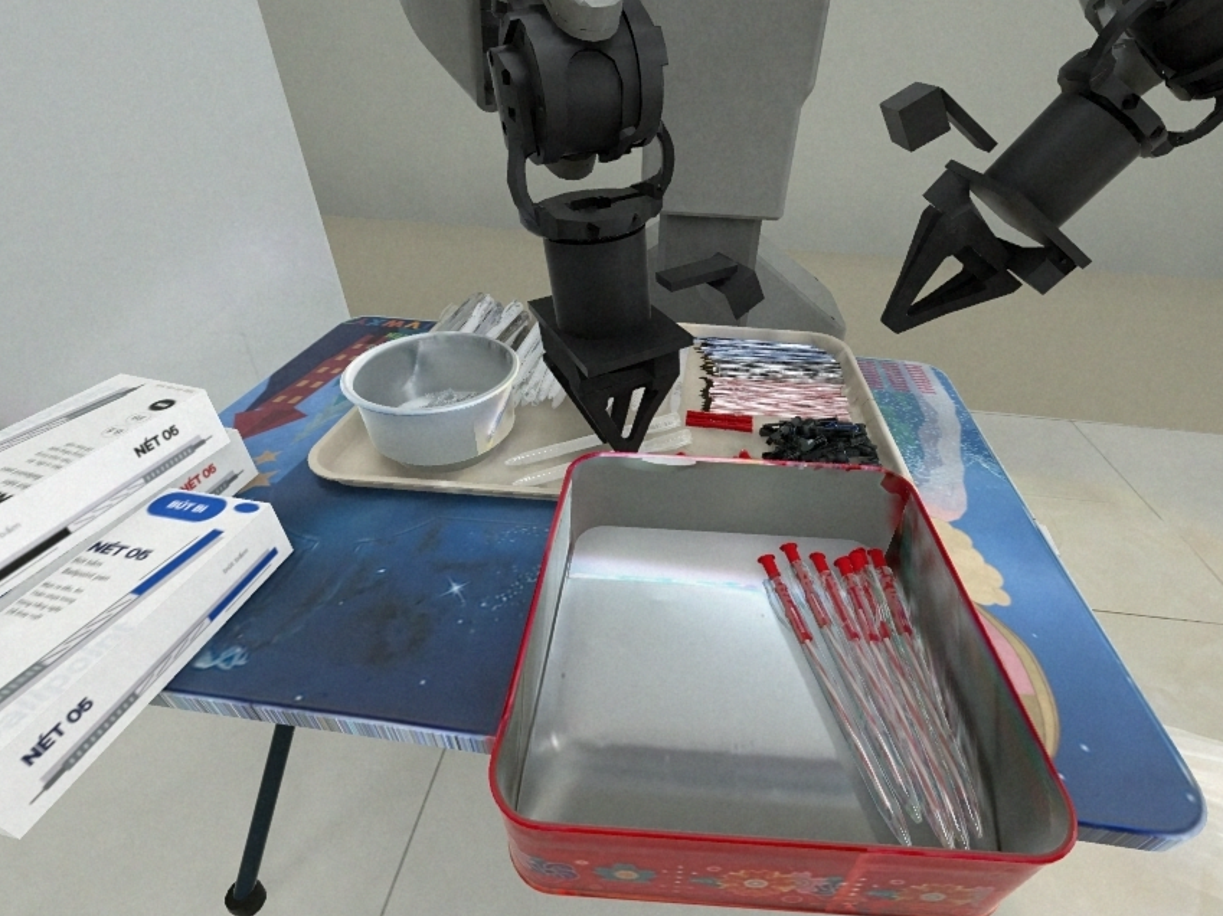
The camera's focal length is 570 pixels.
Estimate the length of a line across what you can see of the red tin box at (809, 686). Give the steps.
Real size ≈ 19.5 cm
Edges: (514, 666), (1022, 702)
Size in the image = √((1022 − 514)² + (702 − 666)²) = 509 px
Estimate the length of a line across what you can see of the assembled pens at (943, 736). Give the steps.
Real size ≈ 14.5 cm
Edges: (875, 549), (980, 838)
Size in the image = √((980 − 875)² + (838 − 549)²) = 307 px
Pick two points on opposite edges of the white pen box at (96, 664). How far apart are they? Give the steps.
Real size ≈ 7.6 cm
Edges: (23, 595), (142, 708)
Size in the image = √((142 − 23)² + (708 − 595)²) = 164 px
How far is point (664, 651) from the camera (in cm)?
28.4
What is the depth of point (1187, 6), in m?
0.276
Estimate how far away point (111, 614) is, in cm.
25.2
